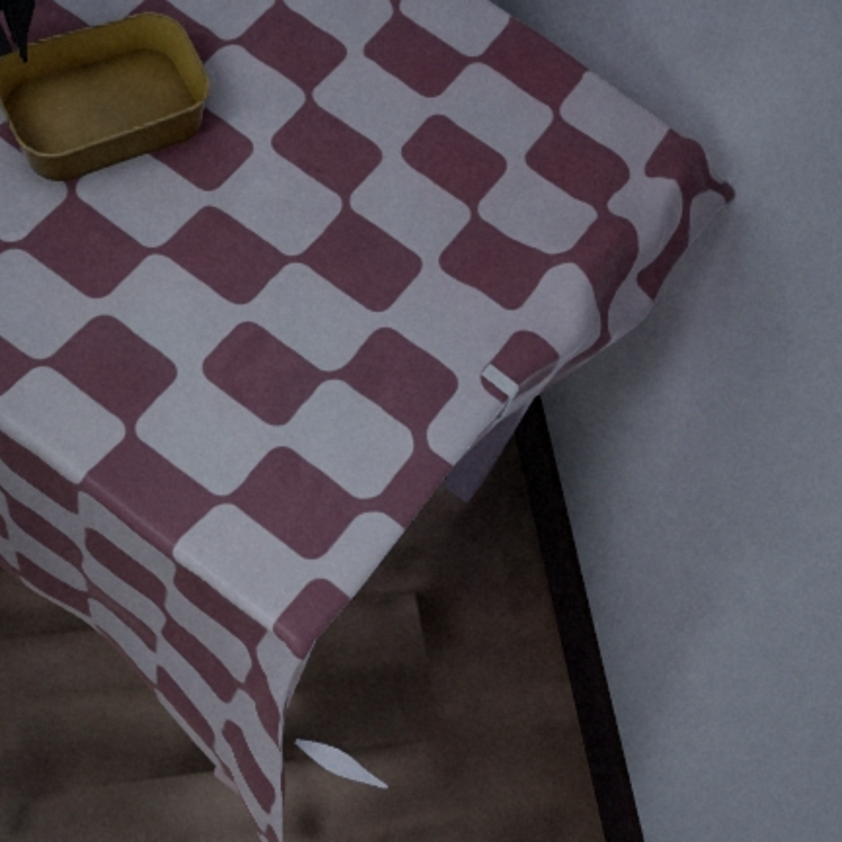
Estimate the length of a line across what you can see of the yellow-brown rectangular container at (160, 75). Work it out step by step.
Physical size ≈ 16.8 cm
Edges: (10, 125), (200, 61)
Size in the image = sqrt((200 - 10)^2 + (125 - 61)^2) = 200 px
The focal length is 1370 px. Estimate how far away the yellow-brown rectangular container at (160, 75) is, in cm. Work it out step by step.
Depth = focal length * physical size / size in the image = 1370 * 16.8 / 200 = 115.1 cm
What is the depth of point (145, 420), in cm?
105.9
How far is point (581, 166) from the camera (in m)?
1.224
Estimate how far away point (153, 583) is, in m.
1.109
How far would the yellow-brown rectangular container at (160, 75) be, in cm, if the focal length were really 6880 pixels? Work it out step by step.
Depth = focal length * physical size / size in the image = 6880 * 16.8 / 200 = 577.9 cm
